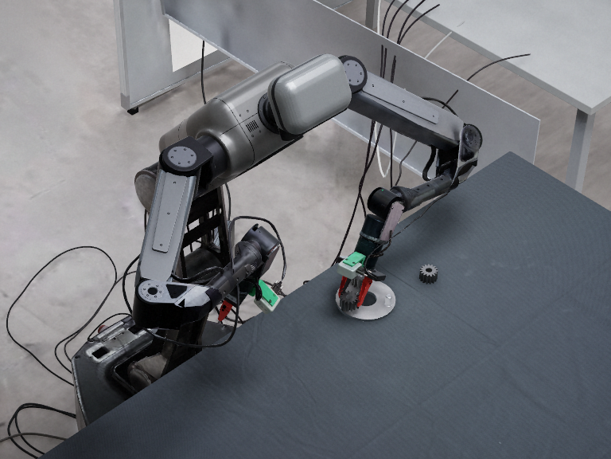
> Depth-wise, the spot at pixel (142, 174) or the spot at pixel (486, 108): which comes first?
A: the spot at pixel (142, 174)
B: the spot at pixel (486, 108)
A
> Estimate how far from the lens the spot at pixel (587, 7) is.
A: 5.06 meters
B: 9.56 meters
A
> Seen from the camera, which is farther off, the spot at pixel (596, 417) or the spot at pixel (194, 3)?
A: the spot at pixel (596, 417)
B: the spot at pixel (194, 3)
B
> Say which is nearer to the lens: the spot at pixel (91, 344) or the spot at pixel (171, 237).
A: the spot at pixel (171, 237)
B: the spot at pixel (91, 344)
A
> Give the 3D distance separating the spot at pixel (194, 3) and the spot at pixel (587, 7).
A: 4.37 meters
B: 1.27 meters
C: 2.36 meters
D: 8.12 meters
B
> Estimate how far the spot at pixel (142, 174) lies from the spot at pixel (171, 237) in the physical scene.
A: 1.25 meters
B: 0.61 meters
B
